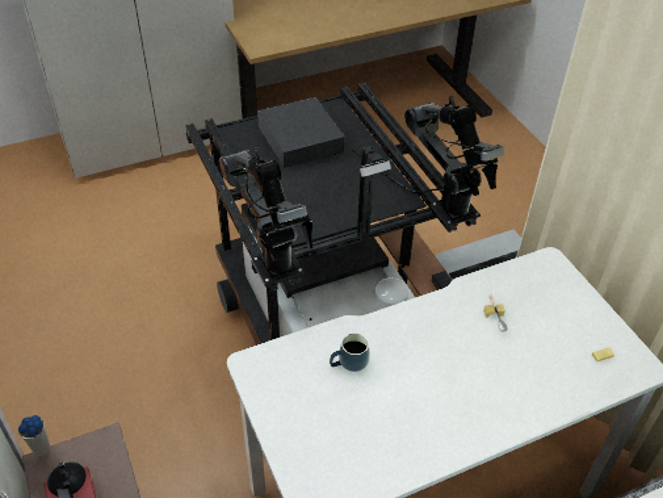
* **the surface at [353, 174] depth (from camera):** 2.64 m
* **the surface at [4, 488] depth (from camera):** 1.92 m
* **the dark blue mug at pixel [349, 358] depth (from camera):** 2.17 m
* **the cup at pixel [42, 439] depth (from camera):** 2.12 m
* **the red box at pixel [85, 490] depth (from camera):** 2.07 m
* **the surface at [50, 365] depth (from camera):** 3.13 m
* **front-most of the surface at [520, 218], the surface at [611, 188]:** the surface at [611, 188]
